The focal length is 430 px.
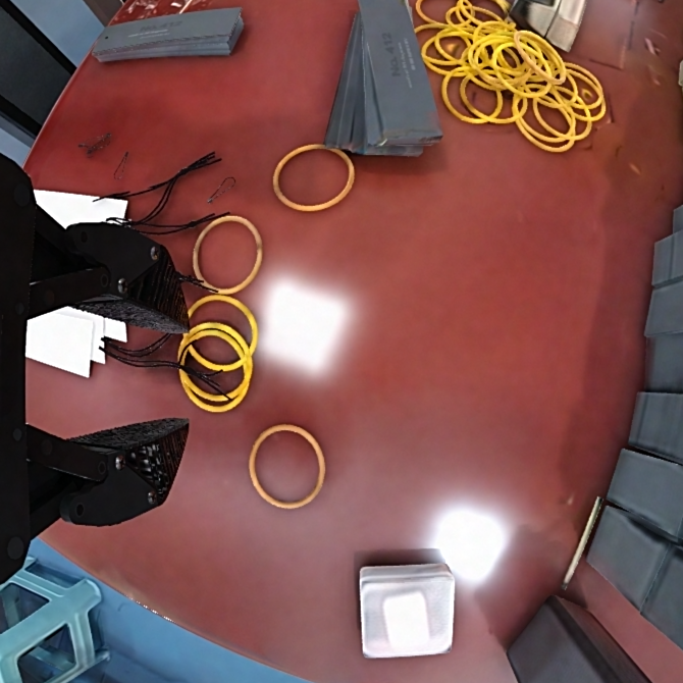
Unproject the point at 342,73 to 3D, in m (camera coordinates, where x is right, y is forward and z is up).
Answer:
(0.001, 0.248, 0.179)

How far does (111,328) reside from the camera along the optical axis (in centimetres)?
24.6

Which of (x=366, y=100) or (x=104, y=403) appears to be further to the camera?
(x=104, y=403)

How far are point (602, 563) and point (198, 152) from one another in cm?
36.1

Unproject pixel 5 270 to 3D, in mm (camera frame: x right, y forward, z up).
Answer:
(-61, 60, 13)

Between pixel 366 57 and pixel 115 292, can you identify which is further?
pixel 366 57

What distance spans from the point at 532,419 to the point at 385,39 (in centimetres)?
24.4

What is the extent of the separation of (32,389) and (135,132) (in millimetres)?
203

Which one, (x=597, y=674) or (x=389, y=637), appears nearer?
(x=597, y=674)

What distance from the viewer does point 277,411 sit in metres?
0.24

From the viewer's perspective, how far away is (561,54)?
241 millimetres

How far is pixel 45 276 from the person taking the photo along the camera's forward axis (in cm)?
9.6

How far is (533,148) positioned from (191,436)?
0.919 ft

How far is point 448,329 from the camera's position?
233mm

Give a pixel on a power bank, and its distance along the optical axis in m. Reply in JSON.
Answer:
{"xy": [572, 650], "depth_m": 0.158}

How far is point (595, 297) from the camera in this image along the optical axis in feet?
0.74

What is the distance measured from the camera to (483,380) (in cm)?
22.9

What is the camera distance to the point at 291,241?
24.4 cm
